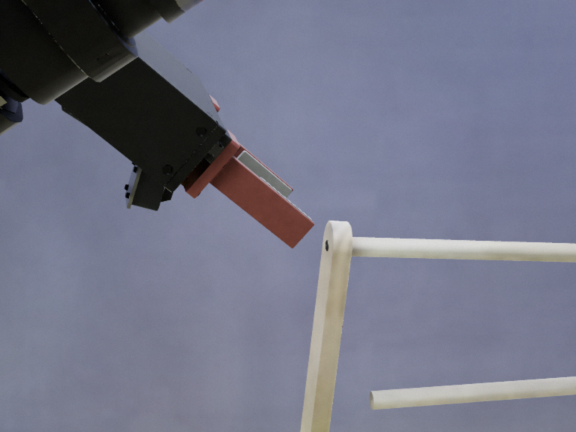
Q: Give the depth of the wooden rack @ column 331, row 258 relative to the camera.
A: 649mm
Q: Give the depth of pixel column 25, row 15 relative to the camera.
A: 301mm
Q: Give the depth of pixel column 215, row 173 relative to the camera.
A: 576mm
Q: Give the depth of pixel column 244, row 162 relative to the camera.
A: 668mm
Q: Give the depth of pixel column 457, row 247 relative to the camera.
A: 669mm
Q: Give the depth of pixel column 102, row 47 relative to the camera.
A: 312mm
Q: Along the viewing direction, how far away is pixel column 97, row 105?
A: 542mm
